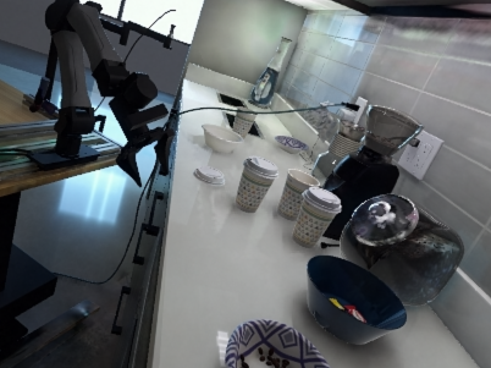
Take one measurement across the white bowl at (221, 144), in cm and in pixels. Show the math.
Physical size ≈ 12.1 cm
Edges: (204, 133), (238, 145)
Size in pixels = √((238 - 204)² + (145 - 133)²) = 36 px
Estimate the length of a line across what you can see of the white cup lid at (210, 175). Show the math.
Physical size ≈ 8.8 cm
Edges: (194, 170), (224, 180)
Size in pixels = √((224 - 194)² + (180 - 170)²) = 32 px
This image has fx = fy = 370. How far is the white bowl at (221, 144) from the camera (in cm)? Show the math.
Distance = focal length · physical size / size in pixels = 370 · 12.1 / 36 = 124.4 cm
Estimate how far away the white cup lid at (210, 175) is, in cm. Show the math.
Distance = focal length · physical size / size in pixels = 370 · 8.8 / 32 = 101.8 cm
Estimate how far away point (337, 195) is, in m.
0.91
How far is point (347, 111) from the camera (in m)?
1.37
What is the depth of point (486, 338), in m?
0.67
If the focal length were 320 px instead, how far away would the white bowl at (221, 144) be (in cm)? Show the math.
Distance = focal length · physical size / size in pixels = 320 · 12.1 / 36 = 107.6 cm
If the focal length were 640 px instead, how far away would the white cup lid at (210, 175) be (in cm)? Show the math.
Distance = focal length · physical size / size in pixels = 640 · 8.8 / 32 = 176.0 cm
